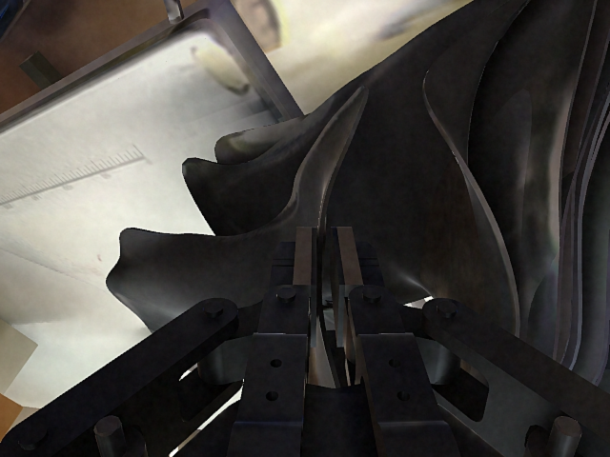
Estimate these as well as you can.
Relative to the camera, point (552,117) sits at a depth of 17 centimetres.
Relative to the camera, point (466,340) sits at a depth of 12 centimetres.
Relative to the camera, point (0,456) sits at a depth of 9 centimetres.
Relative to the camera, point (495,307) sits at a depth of 17 centimetres.
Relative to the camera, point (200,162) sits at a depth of 26 centimetres.
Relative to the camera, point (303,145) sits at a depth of 25 centimetres.
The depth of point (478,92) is 20 centimetres.
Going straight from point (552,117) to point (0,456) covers 17 centimetres.
